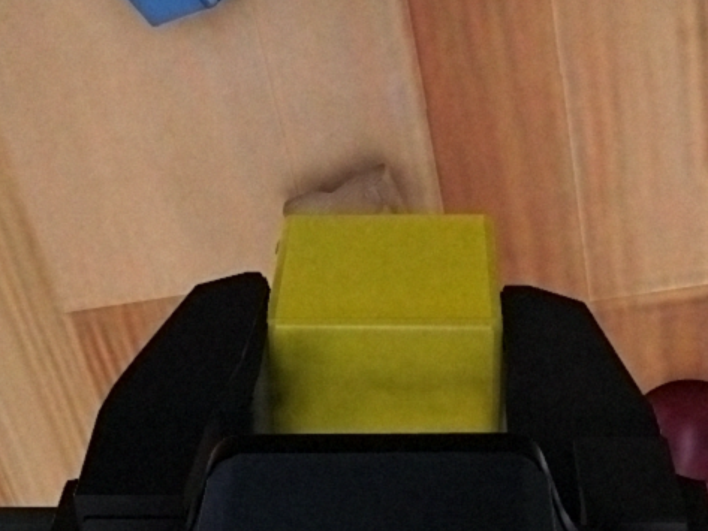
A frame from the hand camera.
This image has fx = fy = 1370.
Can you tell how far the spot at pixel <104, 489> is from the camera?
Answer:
Approximately 140 mm.
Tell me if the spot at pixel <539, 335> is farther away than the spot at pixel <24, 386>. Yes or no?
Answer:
No
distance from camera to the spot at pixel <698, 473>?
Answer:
322 mm.
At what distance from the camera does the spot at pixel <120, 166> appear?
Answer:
Depth: 303 mm.
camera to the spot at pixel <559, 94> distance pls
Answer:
Roughly 291 mm.
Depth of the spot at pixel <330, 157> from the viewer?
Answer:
300 mm from the camera.
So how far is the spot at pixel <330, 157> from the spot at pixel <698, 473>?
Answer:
About 116 mm apart.
